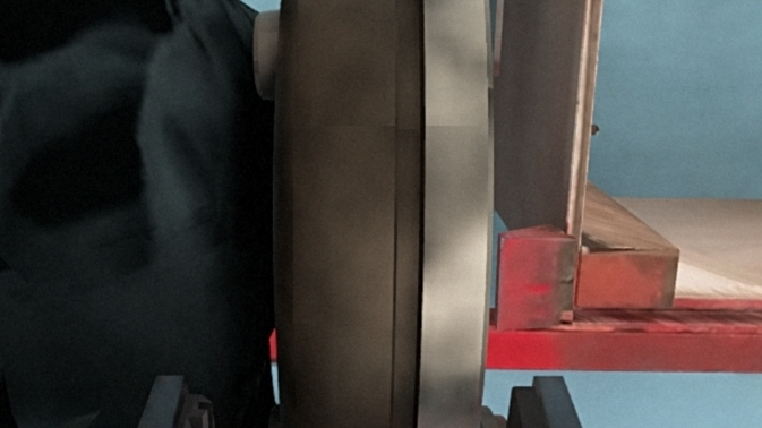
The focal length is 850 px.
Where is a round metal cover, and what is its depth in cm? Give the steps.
Pixel: (336, 59)
Opposite edges: (273, 208), (493, 201)
Span in pixels = √((493 - 273)² + (208 - 201)²) = 220 px
True span ≈ 3.0 cm
Distance = focal length × true span / span in pixels = 850 × 3.0 / 220 = 11.6 cm
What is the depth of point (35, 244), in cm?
11.4
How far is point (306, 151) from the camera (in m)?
0.11
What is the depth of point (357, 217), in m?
0.11
